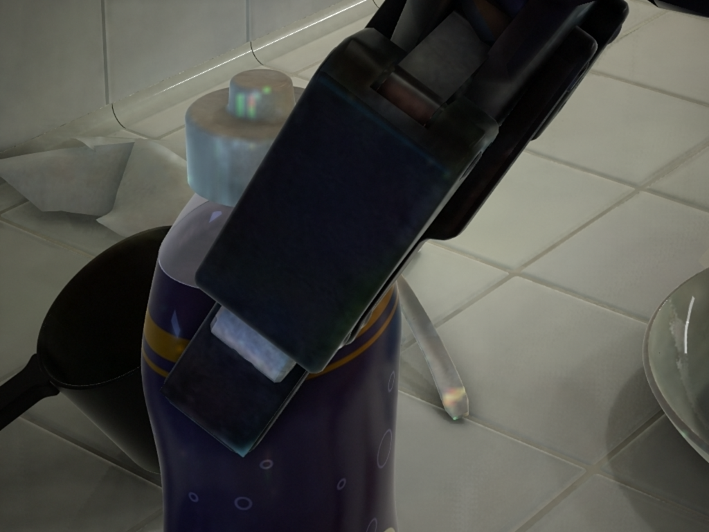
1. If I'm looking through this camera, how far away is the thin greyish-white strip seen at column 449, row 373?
79.0 centimetres
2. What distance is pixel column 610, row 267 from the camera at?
89.3 centimetres
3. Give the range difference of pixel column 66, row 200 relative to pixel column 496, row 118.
58.5 centimetres
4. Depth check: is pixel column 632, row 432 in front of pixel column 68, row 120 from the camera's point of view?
yes
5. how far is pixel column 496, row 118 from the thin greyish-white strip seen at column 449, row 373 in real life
45.7 centimetres
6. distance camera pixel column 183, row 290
38.0 centimetres
